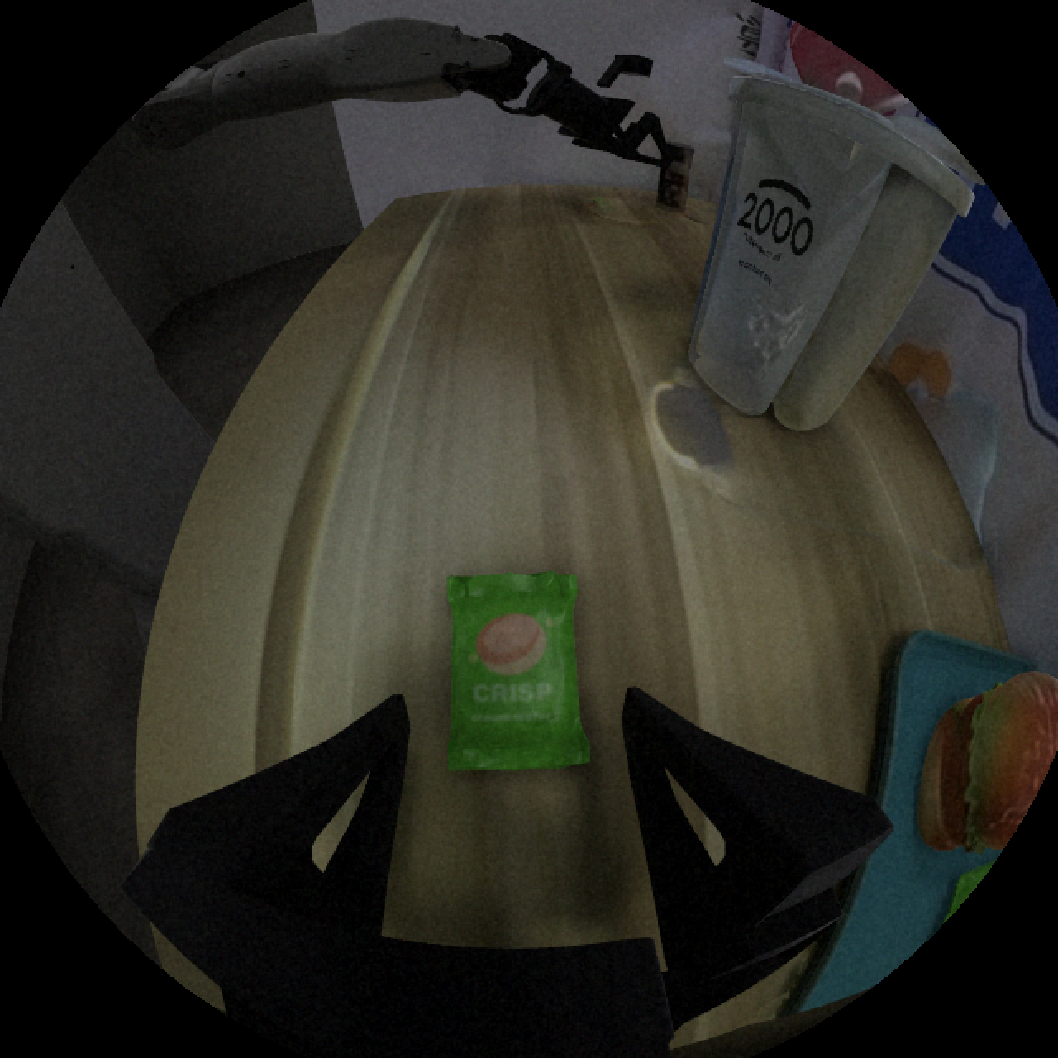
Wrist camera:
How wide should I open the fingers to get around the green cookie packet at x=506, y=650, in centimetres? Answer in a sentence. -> It's about 4.4 centimeters across.
